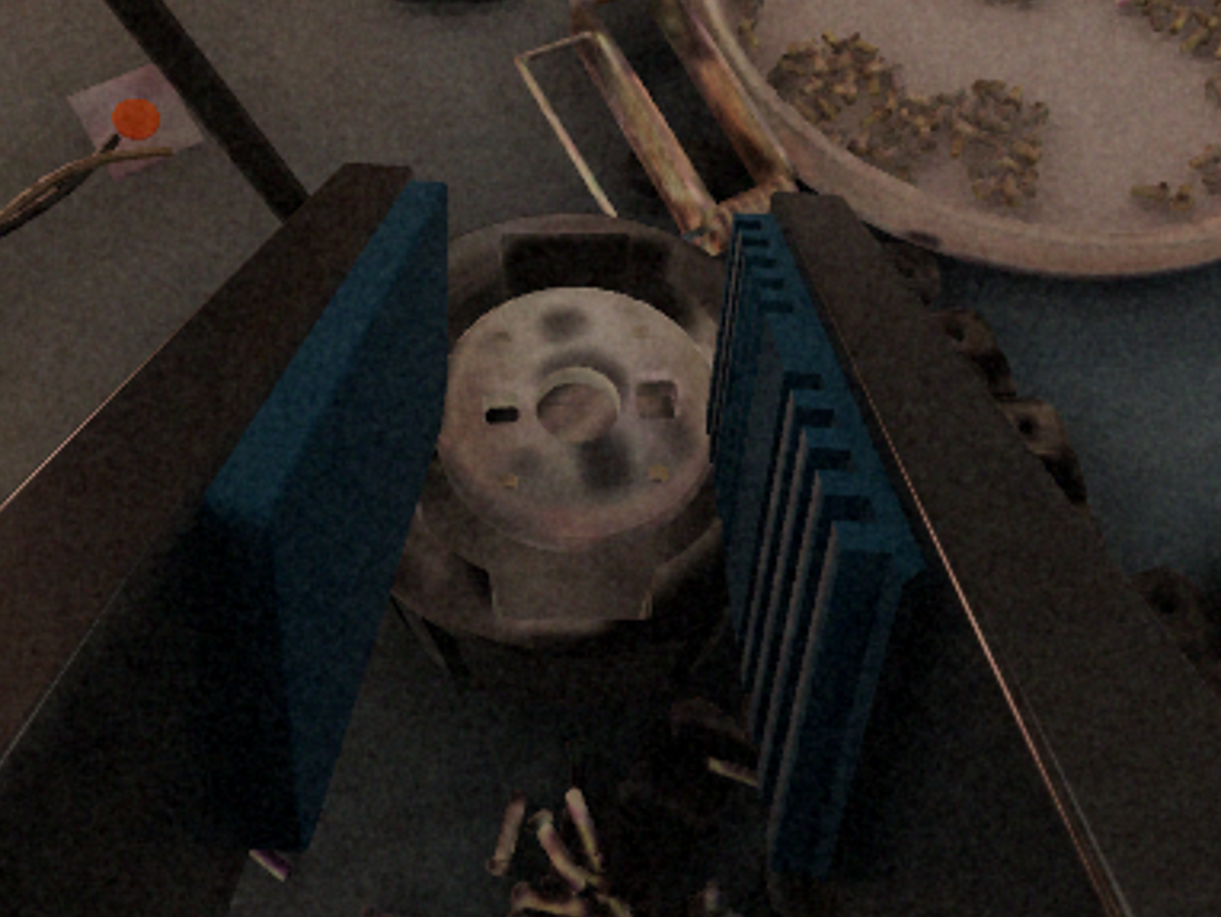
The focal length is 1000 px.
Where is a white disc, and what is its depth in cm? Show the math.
Pixel: (560, 496)
Opposite edges: (441, 420), (706, 420)
Apparent span = 706 - 441 = 265 px
True span ≈ 2.3 cm
Distance from the camera = focal length * true span / apparent span = 1000 * 2.3 / 265 = 8.7 cm
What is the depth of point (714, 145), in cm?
16.3
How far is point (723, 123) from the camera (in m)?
0.164
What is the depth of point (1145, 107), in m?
0.169
